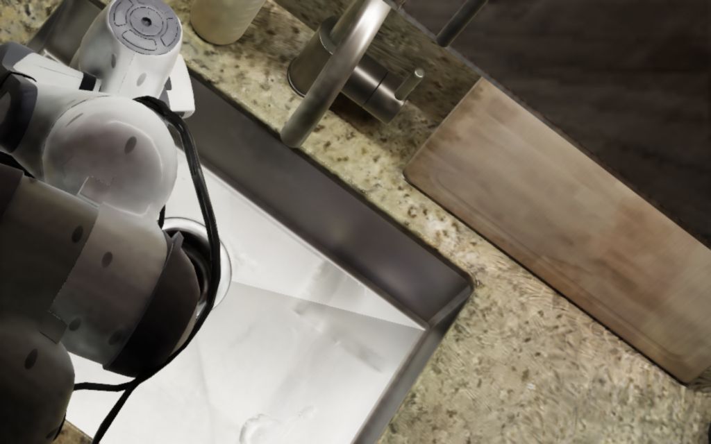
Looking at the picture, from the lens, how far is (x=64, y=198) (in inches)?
73.58

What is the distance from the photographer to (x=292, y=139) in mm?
2258

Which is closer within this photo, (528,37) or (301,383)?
(528,37)

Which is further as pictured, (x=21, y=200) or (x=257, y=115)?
(x=257, y=115)

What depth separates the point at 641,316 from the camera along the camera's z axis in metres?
2.530

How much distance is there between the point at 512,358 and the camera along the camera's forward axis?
2526 mm

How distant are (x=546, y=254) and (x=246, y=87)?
0.357m

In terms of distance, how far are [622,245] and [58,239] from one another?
31.40 inches

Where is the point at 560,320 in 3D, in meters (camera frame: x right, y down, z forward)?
(0.215, 0.104, 2.560)

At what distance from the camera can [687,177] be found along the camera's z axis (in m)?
1.899

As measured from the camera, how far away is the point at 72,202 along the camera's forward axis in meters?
1.870

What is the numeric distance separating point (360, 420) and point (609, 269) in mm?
325

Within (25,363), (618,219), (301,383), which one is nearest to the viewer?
(25,363)

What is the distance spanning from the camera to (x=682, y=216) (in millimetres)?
1942

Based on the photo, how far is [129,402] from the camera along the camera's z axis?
8.337 ft

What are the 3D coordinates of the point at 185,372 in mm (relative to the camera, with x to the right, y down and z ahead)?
(-179, 159, 2576)

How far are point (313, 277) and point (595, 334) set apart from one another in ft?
1.043

